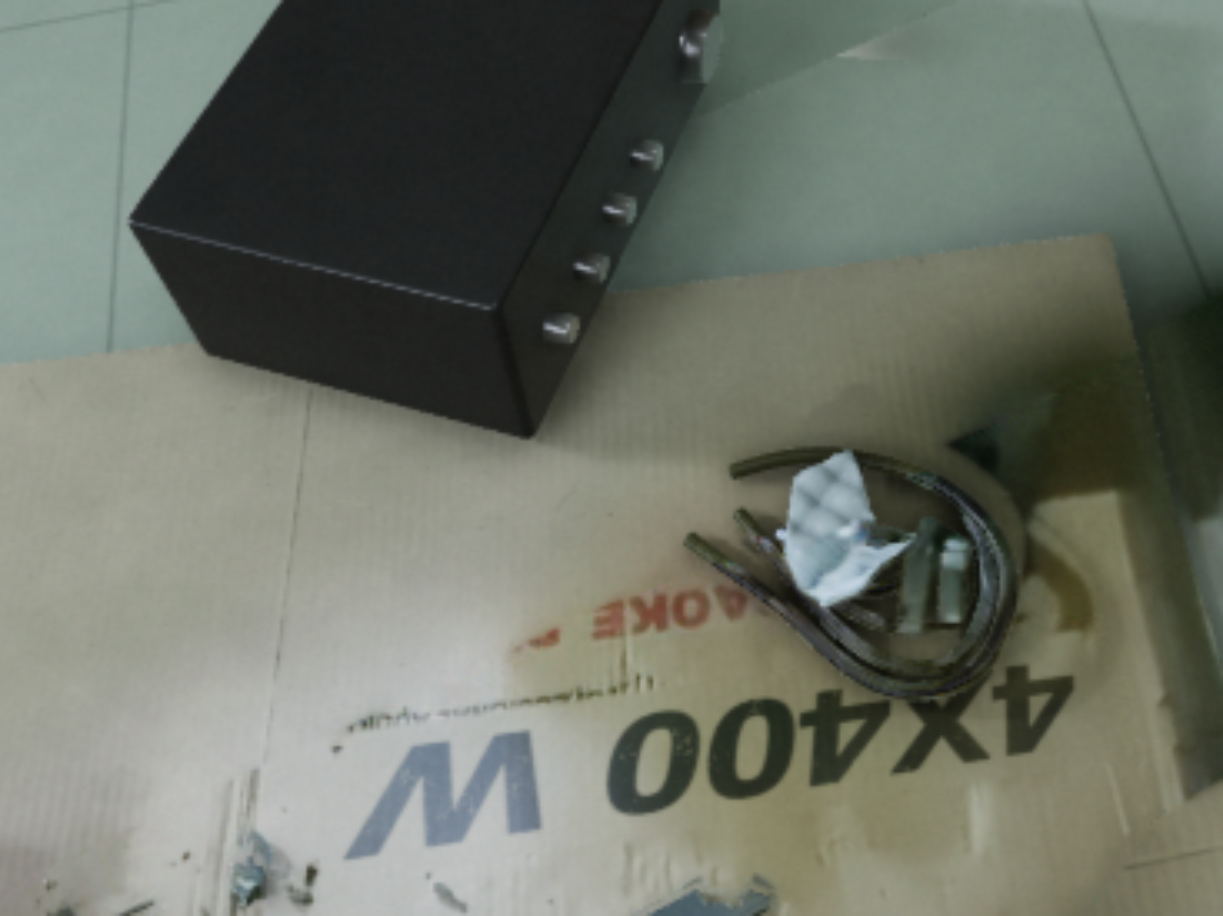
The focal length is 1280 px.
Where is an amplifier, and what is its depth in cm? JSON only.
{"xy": [424, 151], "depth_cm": 61.2}
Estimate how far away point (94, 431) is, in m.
0.699
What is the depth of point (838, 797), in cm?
56.7
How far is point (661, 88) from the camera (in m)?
0.683
